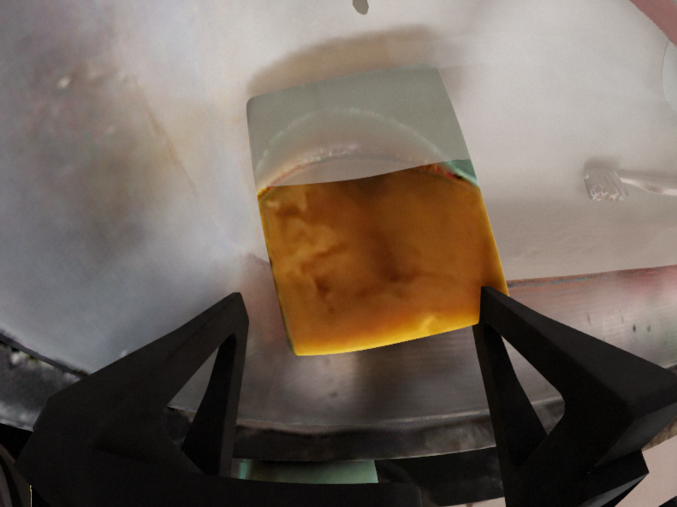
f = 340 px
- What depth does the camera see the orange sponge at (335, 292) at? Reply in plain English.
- 11.5 centimetres from the camera.
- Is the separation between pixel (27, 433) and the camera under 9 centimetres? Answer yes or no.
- No
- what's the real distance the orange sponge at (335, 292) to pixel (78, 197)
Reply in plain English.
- Roughly 8.5 centimetres in a straight line.
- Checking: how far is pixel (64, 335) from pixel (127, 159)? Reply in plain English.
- Somewhere around 5.3 centimetres.
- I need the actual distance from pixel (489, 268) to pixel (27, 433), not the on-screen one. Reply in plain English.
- About 24.4 centimetres, straight-line.
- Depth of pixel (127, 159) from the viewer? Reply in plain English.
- Estimated at 8.2 centimetres.
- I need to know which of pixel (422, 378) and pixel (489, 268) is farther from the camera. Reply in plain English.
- Pixel (422, 378), it's more distant.
